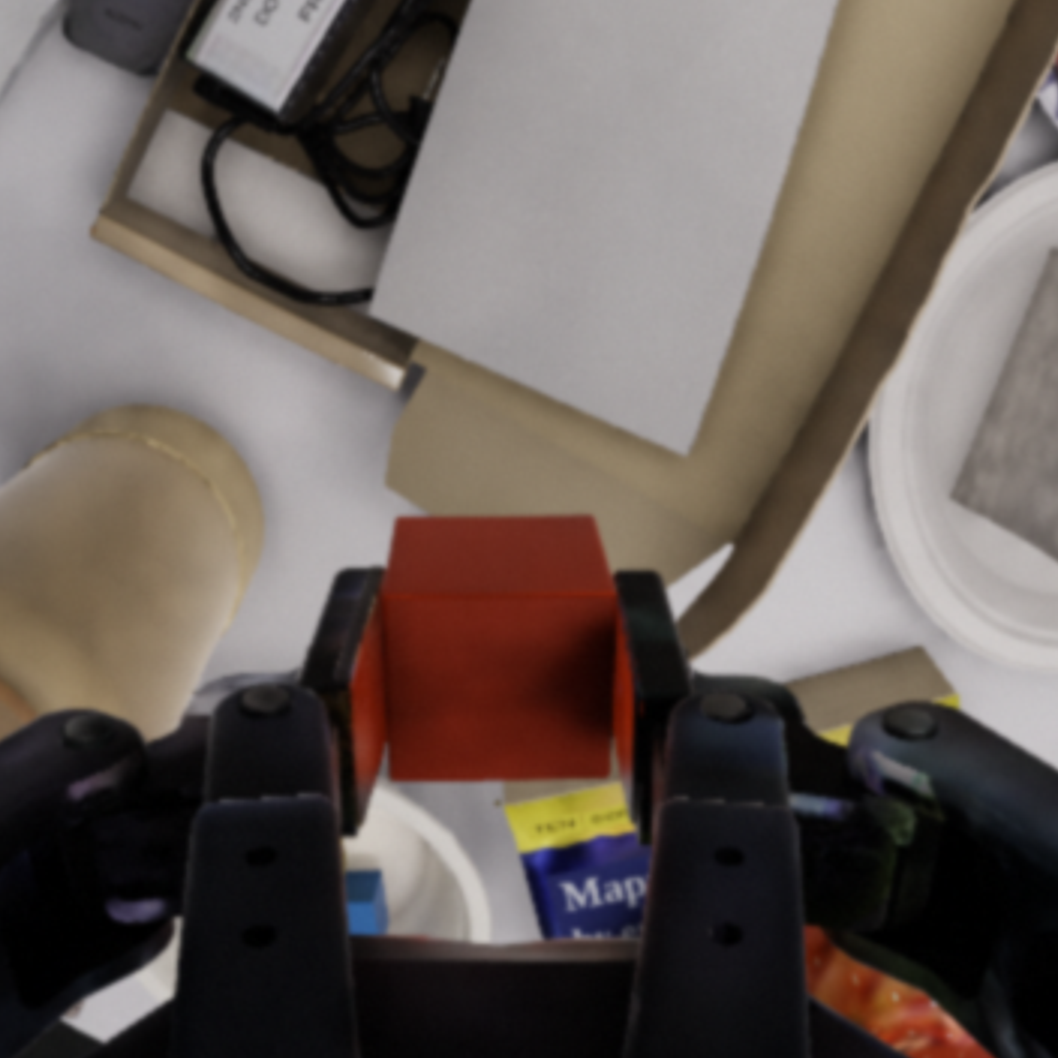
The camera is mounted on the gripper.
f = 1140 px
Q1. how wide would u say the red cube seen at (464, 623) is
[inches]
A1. approx. 1.2 inches

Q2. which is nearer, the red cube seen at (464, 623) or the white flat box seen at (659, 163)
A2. the red cube

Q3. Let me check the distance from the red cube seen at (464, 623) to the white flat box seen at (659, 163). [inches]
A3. approx. 9.4 inches

